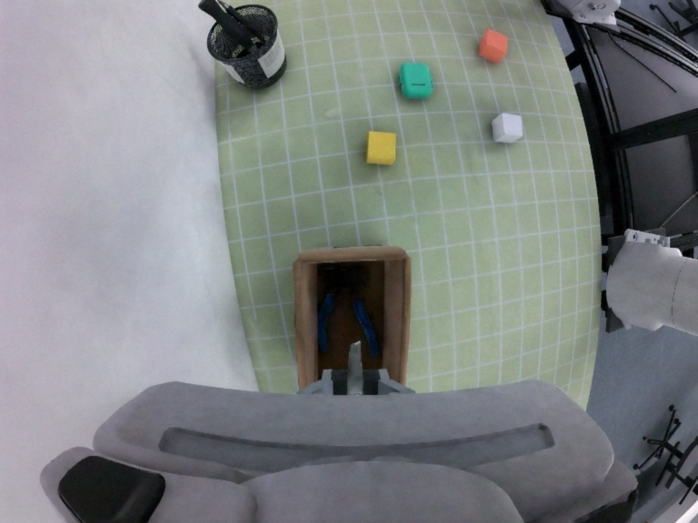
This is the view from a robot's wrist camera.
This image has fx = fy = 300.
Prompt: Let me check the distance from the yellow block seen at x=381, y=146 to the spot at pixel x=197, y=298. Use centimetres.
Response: About 27.3 cm.

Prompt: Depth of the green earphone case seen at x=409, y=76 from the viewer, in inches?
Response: Approximately 13.9 in.

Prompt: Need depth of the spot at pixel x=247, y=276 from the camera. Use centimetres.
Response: Approximately 40.2 cm.

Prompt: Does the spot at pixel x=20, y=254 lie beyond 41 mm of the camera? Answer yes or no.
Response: Yes.

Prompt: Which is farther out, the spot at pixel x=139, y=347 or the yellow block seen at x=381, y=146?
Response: I think the yellow block seen at x=381, y=146.

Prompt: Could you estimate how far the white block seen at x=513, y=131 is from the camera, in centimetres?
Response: 35.1 cm or so.

